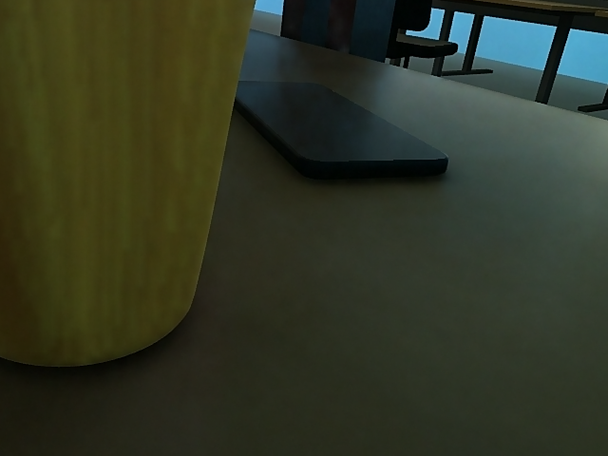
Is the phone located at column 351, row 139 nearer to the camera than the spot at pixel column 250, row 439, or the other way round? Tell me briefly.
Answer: The spot at pixel column 250, row 439.
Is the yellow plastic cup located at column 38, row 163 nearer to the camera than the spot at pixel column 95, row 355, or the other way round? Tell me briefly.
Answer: The yellow plastic cup located at column 38, row 163.
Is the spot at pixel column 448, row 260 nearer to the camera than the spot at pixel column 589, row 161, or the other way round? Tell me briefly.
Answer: The spot at pixel column 448, row 260.
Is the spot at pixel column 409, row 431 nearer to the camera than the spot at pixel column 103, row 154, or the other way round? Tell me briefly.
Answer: The spot at pixel column 103, row 154.
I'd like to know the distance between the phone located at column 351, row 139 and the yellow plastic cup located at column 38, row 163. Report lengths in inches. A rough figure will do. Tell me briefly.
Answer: ~8 inches
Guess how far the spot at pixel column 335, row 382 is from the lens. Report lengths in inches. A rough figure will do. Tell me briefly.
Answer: Around 5 inches.
